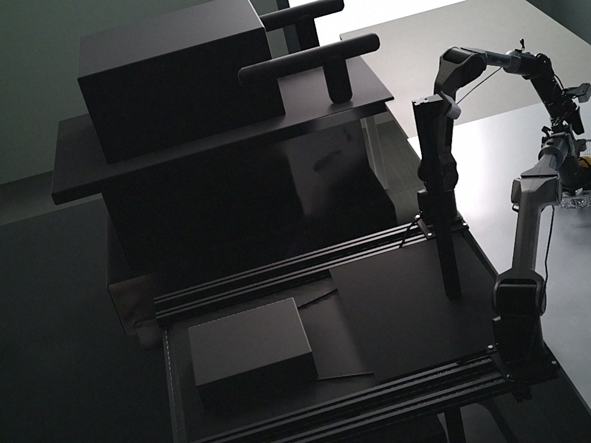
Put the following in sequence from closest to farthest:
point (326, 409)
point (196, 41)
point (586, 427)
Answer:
point (326, 409)
point (586, 427)
point (196, 41)

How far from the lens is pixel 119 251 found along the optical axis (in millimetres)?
3663

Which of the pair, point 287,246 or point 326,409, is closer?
point 326,409

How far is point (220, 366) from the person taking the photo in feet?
6.819

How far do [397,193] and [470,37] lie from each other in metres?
0.871

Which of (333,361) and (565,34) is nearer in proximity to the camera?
(333,361)

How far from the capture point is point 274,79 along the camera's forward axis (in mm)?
3293

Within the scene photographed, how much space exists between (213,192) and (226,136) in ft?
0.734

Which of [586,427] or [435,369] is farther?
[586,427]

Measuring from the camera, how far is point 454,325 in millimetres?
2092

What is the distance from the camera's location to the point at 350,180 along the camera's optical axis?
349.7 centimetres

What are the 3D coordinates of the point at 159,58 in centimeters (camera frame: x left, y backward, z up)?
(45.3, -318.7, 54.4)

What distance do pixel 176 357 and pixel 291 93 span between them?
152.2cm

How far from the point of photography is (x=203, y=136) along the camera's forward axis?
3.339 metres

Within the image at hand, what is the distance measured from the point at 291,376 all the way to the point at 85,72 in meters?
1.569

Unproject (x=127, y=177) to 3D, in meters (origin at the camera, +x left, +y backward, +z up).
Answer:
(0.572, -3.248, 0.150)

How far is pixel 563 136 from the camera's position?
2224mm

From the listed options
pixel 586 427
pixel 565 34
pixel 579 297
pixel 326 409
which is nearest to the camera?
pixel 326 409

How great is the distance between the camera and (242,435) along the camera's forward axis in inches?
76.30

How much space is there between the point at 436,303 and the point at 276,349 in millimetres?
385

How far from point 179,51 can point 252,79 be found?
0.855 feet

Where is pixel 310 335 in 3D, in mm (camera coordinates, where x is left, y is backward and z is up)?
(-34, -2224, -265)

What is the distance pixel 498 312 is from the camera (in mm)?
1886
